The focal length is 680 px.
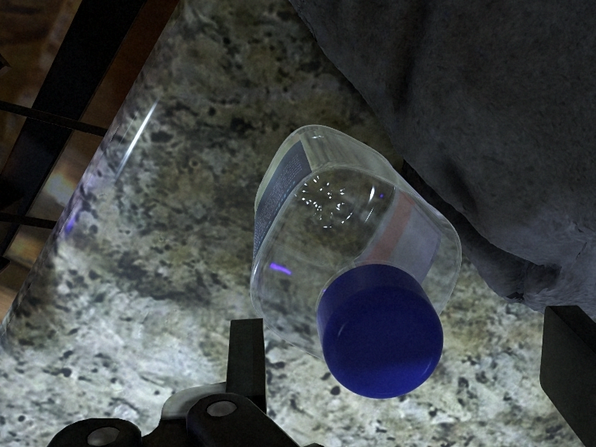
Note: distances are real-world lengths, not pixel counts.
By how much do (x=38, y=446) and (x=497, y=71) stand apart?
0.303 m

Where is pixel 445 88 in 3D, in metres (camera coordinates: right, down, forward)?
(0.058, -0.053, 0.268)

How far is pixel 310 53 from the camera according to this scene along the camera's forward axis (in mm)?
323

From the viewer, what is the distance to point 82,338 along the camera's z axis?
0.355 m

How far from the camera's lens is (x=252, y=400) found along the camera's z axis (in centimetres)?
12.0

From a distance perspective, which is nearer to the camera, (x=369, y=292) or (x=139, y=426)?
(x=369, y=292)

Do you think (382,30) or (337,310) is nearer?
(337,310)

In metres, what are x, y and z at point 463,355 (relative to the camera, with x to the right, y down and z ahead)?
(0.090, 0.071, 0.369)

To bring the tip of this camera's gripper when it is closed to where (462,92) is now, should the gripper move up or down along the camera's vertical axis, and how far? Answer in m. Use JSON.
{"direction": "up", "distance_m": 0.078}

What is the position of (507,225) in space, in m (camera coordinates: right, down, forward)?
(0.086, 0.001, 0.279)

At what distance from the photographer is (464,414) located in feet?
1.242

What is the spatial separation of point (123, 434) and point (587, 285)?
0.856 ft

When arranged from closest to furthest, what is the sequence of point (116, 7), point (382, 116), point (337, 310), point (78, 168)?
1. point (337, 310)
2. point (382, 116)
3. point (116, 7)
4. point (78, 168)

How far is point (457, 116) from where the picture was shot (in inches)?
10.38

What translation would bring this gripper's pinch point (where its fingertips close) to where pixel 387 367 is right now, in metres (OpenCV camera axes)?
(-0.002, 0.008, 0.002)

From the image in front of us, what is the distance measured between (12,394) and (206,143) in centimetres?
17.1

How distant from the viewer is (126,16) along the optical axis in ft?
3.365

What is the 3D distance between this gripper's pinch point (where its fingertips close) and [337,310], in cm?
1.6

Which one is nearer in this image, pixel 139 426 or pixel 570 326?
pixel 570 326

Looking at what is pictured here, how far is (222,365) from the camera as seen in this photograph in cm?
36.3

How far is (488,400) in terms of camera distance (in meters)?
0.377

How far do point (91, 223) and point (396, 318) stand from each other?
21.7cm

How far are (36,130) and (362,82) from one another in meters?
0.888

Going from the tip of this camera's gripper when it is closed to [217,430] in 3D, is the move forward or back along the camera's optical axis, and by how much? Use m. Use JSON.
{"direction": "back", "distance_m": 0.061}

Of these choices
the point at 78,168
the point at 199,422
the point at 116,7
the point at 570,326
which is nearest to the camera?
the point at 199,422

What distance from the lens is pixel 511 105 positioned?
10.28 inches

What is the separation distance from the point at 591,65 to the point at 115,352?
0.876 feet
